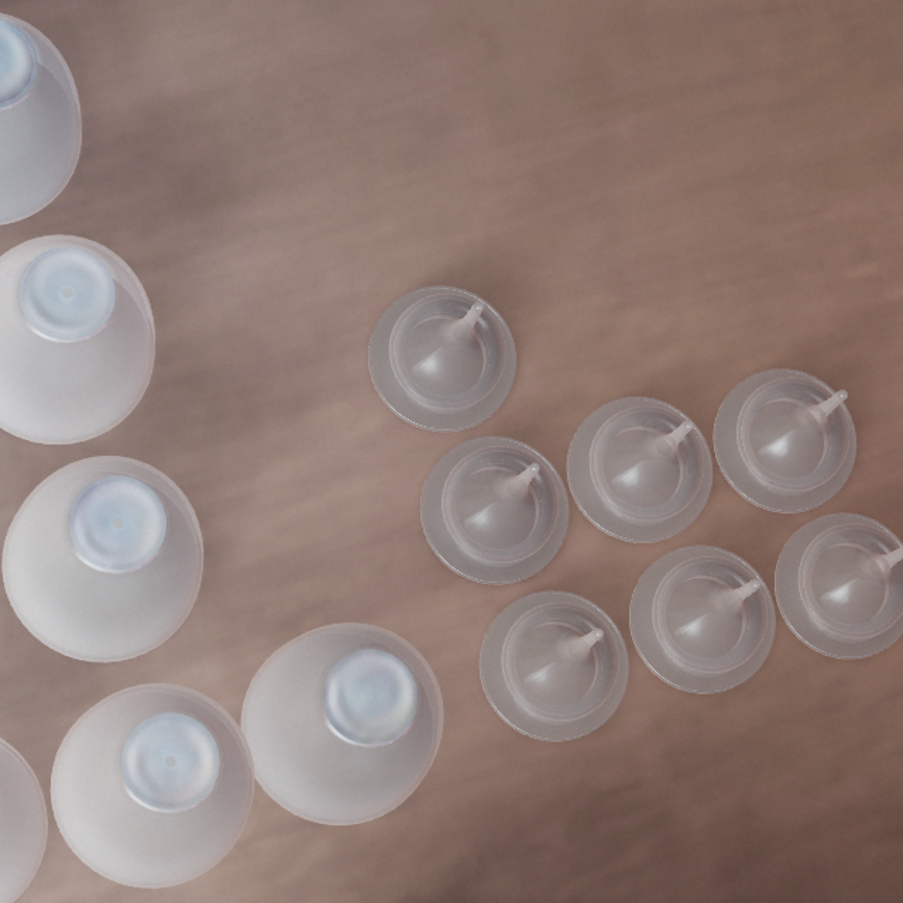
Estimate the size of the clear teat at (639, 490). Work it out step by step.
True span ≈ 3.5 cm
Edges: (639, 396), (639, 543)
Apparent span = 543 − 396 = 147 px
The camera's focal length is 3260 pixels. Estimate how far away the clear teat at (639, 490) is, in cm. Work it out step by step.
Distance = focal length × true span / apparent span = 3260 × 3.5 / 147 = 77.6 cm
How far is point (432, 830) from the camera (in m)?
0.741
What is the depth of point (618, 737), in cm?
75.5
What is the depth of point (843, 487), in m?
0.779
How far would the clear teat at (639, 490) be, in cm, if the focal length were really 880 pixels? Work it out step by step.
Distance = focal length × true span / apparent span = 880 × 3.5 / 147 = 21.0 cm
